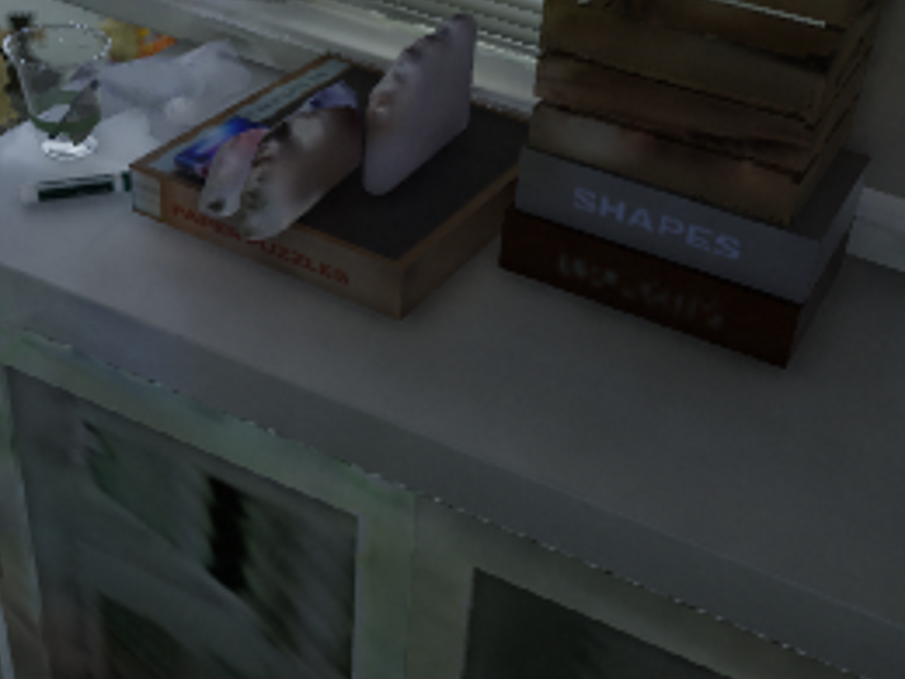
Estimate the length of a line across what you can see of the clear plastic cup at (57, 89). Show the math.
Physical size ≈ 12.9 cm
Opposite edges: (57, 25), (57, 159)
Apparent size = 159 − 25 = 134 px
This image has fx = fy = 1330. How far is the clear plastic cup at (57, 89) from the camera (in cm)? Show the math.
Distance from the camera = focal length × physical size / apparent size = 1330 × 12.9 / 134 = 128.0 cm
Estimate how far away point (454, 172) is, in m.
1.22
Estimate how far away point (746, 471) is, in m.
0.99
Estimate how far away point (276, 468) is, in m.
1.14
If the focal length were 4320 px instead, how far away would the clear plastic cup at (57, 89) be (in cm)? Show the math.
Distance from the camera = focal length × physical size / apparent size = 4320 × 12.9 / 134 = 415.9 cm
